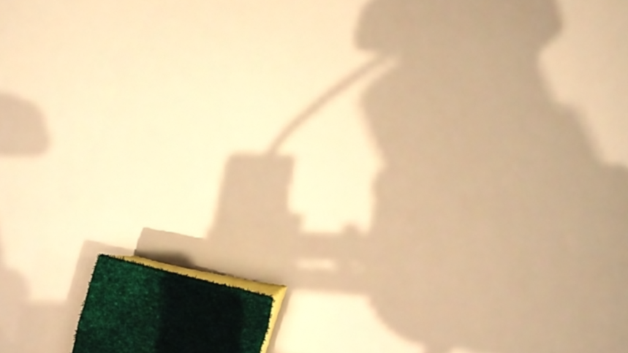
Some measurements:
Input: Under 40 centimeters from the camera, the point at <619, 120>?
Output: yes
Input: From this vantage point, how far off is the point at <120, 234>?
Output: 22.4 centimeters
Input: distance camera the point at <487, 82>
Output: 24.3 centimeters
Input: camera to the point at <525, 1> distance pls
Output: 25.0 centimeters
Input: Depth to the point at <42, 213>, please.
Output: 22.4 centimeters
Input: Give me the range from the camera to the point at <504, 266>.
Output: 22.9 centimeters
